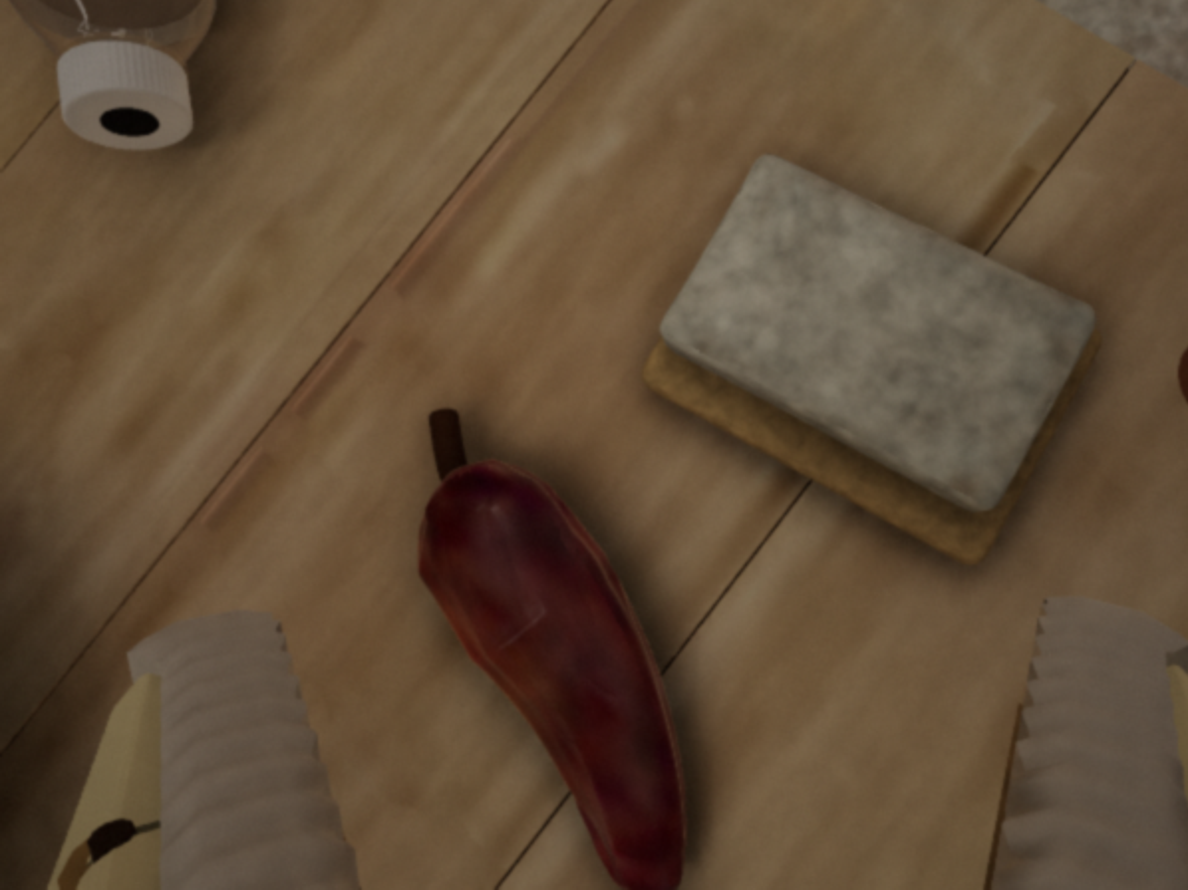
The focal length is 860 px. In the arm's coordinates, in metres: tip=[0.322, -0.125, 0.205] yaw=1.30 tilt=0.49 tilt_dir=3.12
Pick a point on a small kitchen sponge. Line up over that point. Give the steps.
Small kitchen sponge: at (946, 424)
Where the gripper would land: (706, 606)
Gap right in the image ≈ 0.067 m
Gap up in the image ≈ 0.051 m
Image right, in the arm's axes = (cos(yaw), sin(yaw)) = (cos(1.30), sin(1.30)) = (0.267, 0.964)
Image up, in the arm's axes = (-sin(yaw), cos(yaw)) = (-0.964, 0.267)
Move = gap right × image right + gap up × image up = 0.067 × (0.267, 0.964) + 0.051 × (-0.964, 0.267) = (-0.031, 0.078) m
New position = tip + move = (0.322, -0.125) + (-0.031, 0.078) = (0.291, -0.047) m
Distance to move = √((-0.031)² + 0.078²) = 0.084 m
Lined up already (within 0.02 m)? 0.084 ≥ 0.02, so no
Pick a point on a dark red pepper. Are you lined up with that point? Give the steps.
Dark red pepper: at (523, 616)
Where the gripper would land: (706, 606)
Gap right in the image ≈ -0.048 m
Gap up in the image ≈ -0.001 m
Image right, in the arm's axes = (cos(yaw), sin(yaw)) = (cos(1.30), sin(1.30)) = (0.267, 0.964)
Image up, in the arm's axes = (-sin(yaw), cos(yaw)) = (-0.964, 0.267)
Move = gap right × image right + gap up × image up = -0.048 × (0.267, 0.964) + (-0.001) × (-0.964, 0.267) = (-0.012, -0.047) m
New position = tip + move = (0.322, -0.125) + (-0.012, -0.047) = (0.310, -0.172) m
Distance to move = √((-0.012)² + (-0.047)²) = 0.049 m
Lined up (within 0.02 m)? 0.049 ≥ 0.02, so no
